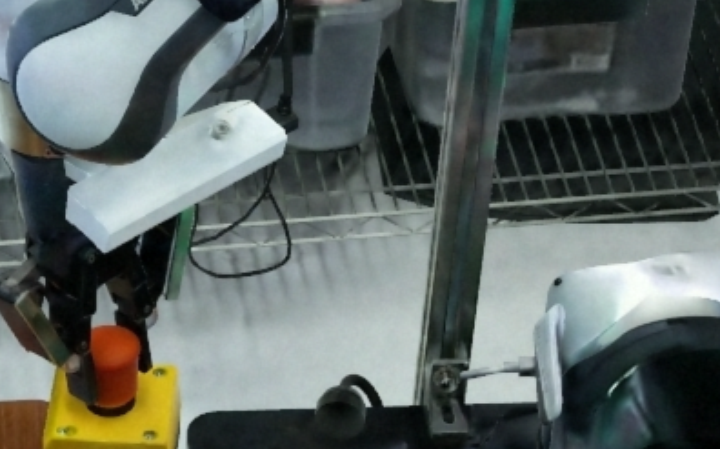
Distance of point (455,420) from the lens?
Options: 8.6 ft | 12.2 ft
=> 8.6 ft
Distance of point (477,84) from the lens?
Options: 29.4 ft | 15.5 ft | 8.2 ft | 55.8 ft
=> 8.2 ft
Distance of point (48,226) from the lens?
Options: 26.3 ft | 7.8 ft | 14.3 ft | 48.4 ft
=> 7.8 ft
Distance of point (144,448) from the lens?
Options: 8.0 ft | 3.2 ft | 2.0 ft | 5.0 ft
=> 8.0 ft
